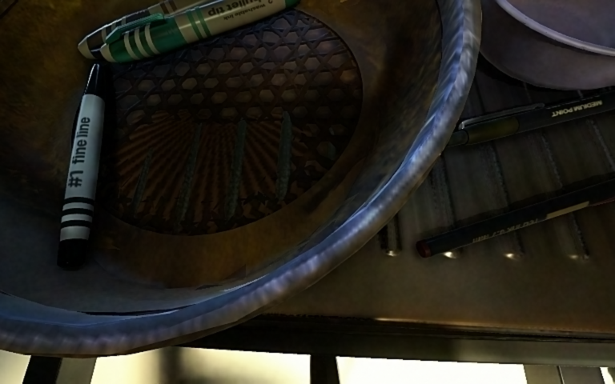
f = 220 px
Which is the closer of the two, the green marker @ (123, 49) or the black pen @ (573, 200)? The black pen.
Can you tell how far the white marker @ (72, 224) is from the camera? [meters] 0.104 meters.
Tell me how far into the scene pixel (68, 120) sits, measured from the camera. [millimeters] 146 millimeters.
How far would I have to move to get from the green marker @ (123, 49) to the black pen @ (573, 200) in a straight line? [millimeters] 266 millimeters.
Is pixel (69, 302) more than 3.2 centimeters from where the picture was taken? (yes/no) Yes.
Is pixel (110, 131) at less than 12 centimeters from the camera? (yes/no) No.
